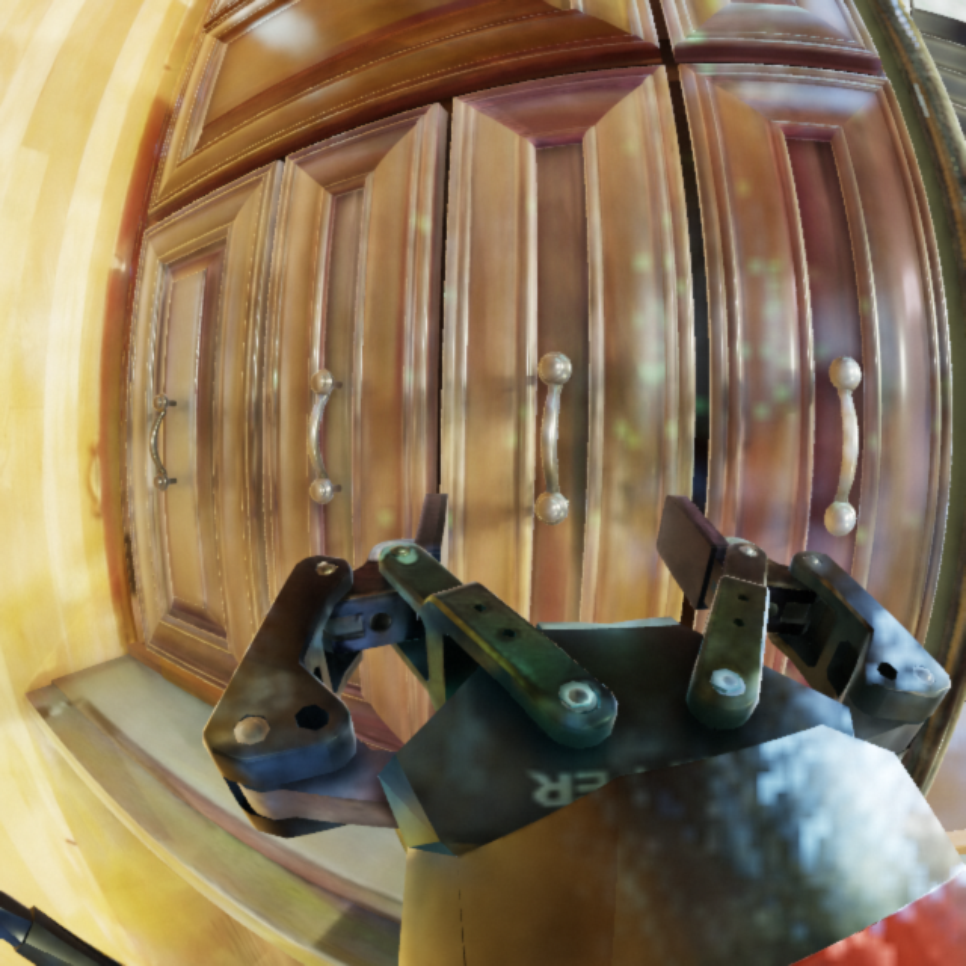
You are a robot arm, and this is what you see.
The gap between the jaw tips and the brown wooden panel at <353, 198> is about 31.4 centimetres.
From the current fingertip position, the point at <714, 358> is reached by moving 10.4 centimetres right, 4.2 centimetres up and 9.8 centimetres forward.
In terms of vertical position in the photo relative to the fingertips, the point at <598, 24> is further up.
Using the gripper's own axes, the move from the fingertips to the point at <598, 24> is 6.3 centimetres right, 28.4 centimetres up and 19.5 centimetres forward.
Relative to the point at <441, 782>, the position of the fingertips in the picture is higher.
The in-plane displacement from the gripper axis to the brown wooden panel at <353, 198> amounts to 12.0 centimetres left and 15.1 centimetres up.
